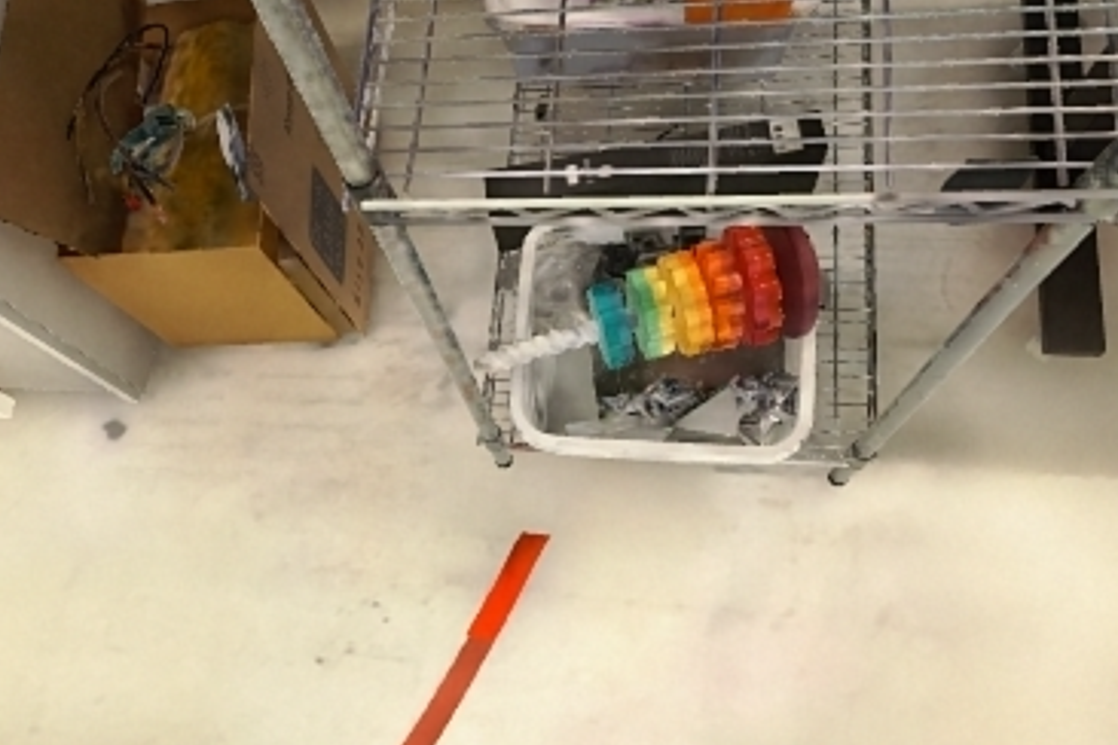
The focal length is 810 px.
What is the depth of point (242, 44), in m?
1.269
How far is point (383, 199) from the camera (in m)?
0.610
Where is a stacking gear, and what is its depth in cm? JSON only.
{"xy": [725, 325], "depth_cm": 93.3}
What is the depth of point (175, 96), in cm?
126.5
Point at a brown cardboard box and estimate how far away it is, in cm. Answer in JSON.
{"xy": [160, 196], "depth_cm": 120.1}
